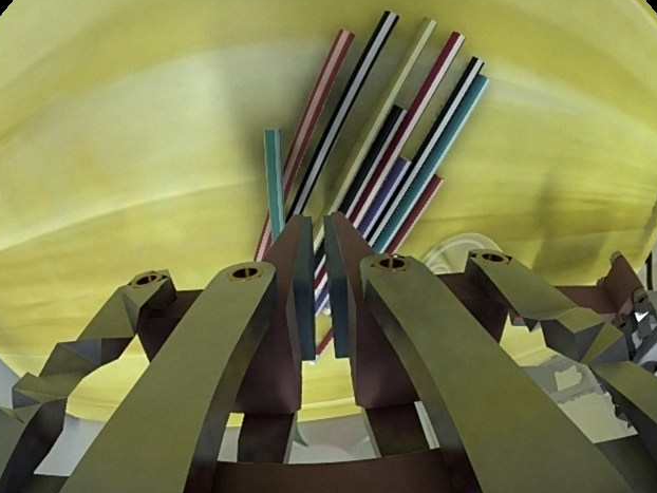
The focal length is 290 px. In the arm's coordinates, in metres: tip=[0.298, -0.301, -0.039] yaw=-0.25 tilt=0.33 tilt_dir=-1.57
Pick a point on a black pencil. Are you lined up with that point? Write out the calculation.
Black pencil: pixel (340, 120)
Where the gripper would land: (309, 195)
Error right in the picture ≈ 0.016 m
Error up in the picture ≈ 0.037 m
Picture right, in the arm's axes = (cos(yaw), sin(yaw)) = (cos(-0.25), sin(-0.25)) = (0.969, -0.247)
Picture up, in the arm's axes = (-sin(yaw), cos(yaw)) = (0.247, 0.969)
Move = error right · picture right + error up · picture up = 0.016 · (0.969, -0.247) + 0.037 · (0.247, 0.969) = (0.025, 0.032) m
Target = tip + move = (0.298, -0.301) + (0.025, 0.032) = (0.323, -0.269) m
Length of the move = √(0.025² + 0.032²) = 0.041 m
Lined up (within 0.02 m)? 0.041 ≥ 0.02, so no
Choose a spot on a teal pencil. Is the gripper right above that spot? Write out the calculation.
Teal pencil: pixel (277, 194)
Where the gripper would land: (309, 195)
Error right in the picture ≈ -0.015 m
Error up in the picture ≈ 0.006 m
Picture right, in the arm's axes = (cos(yaw), sin(yaw)) = (cos(-0.25), sin(-0.25)) = (0.969, -0.247)
Picture up, in the arm's axes = (-sin(yaw), cos(yaw)) = (0.247, 0.969)
Move = error right · picture right + error up · picture up = -0.015 · (0.969, -0.247) + 0.006 · (0.247, 0.969) = (-0.013, 0.010) m
Target = tip + move = (0.298, -0.301) + (-0.013, 0.010) = (0.285, -0.291) m
Length of the move = √((-0.013)² + 0.010²) = 0.016 m
Lined up (within 0.02 m)? 0.016 < 0.02, so yes
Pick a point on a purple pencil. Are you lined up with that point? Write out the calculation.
Purple pencil: pixel (368, 226)
Where the gripper would land: (309, 195)
Error right in the picture ≈ 0.031 m
Error up in the picture ≈ -0.020 m
Picture right, in the arm's axes = (cos(yaw), sin(yaw)) = (cos(-0.25), sin(-0.25)) = (0.969, -0.247)
Picture up, in the arm's axes = (-sin(yaw), cos(yaw)) = (0.247, 0.969)
Move = error right · picture right + error up · picture up = 0.031 · (0.969, -0.247) + (-0.020) · (0.247, 0.969) = (0.025, -0.027) m
Target = tip + move = (0.298, -0.301) + (0.025, -0.027) = (0.323, -0.328) m
Length of the move = √(0.025² + (-0.027)²) = 0.037 m
Lined up (within 0.02 m)? 0.037 ≥ 0.02, so no
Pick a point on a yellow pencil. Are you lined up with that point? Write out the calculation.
Yellow pencil: pixel (409, 60)
Where the gripper would land: (309, 195)
Error right in the picture ≈ 0.047 m
Error up in the picture ≈ 0.067 m
Picture right, in the arm's axes = (cos(yaw), sin(yaw)) = (cos(-0.25), sin(-0.25)) = (0.969, -0.247)
Picture up, in the arm's axes = (-sin(yaw), cos(yaw)) = (0.247, 0.969)
Move = error right · picture right + error up · picture up = 0.047 · (0.969, -0.247) + 0.067 · (0.247, 0.969) = (0.062, 0.053) m
Target = tip + move = (0.298, -0.301) + (0.062, 0.053) = (0.360, -0.248) m
Length of the move = √(0.062² + 0.053²) = 0.082 m
Lined up (within 0.02 m)? 0.082 ≥ 0.02, so no
